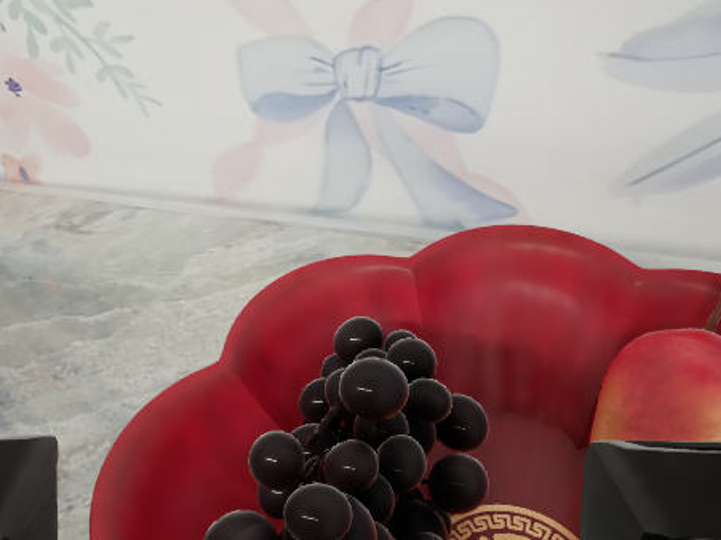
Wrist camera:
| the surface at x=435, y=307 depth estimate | 0.27 meters |
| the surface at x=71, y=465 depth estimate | 0.25 meters |
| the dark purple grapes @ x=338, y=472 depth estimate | 0.16 meters |
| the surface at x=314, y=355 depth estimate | 0.26 meters |
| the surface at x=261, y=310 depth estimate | 0.25 meters |
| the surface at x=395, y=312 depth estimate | 0.26 meters |
